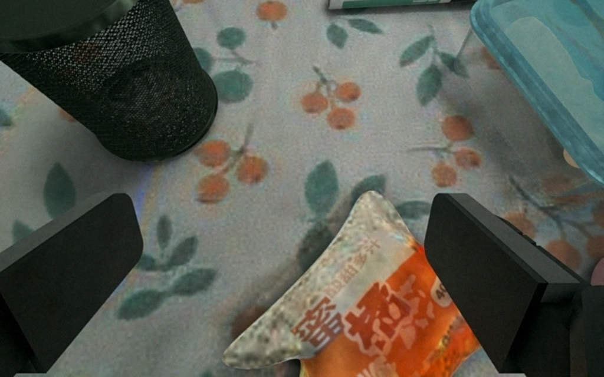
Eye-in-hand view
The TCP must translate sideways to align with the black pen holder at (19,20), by ninety-seven millimetres left.
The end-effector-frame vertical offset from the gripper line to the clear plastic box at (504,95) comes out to twenty-four millimetres up.
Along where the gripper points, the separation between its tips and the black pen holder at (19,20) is forty-one millimetres.
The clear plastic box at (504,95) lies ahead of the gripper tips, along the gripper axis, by one hundred eleven millimetres.
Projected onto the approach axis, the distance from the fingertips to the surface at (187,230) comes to seventy-three millimetres.
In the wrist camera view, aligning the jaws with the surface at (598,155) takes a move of one hundred fifty-four millimetres right and zero millimetres up.
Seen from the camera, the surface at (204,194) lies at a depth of one hundred eighty-four millimetres.
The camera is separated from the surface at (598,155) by one hundred forty-one millimetres.
